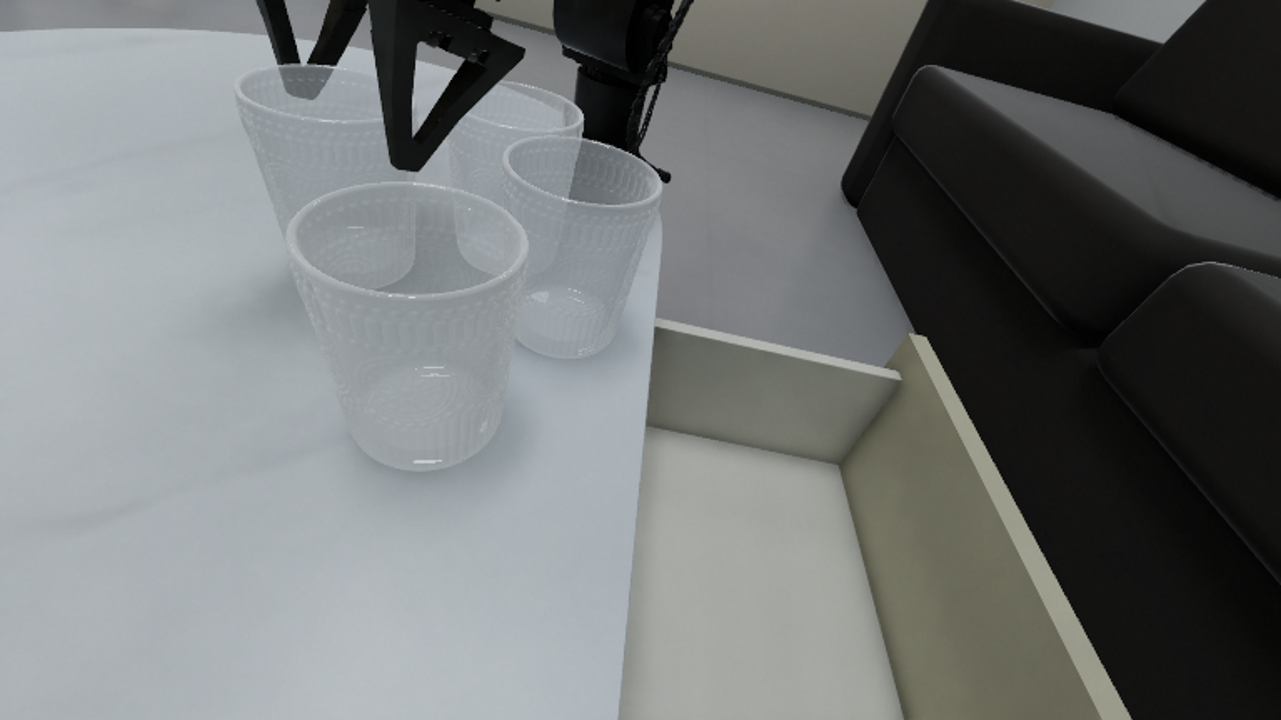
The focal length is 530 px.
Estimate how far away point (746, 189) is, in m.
1.569
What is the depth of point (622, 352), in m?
0.318
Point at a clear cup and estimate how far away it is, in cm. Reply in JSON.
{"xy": [589, 194], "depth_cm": 30.2}
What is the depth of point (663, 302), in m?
1.039
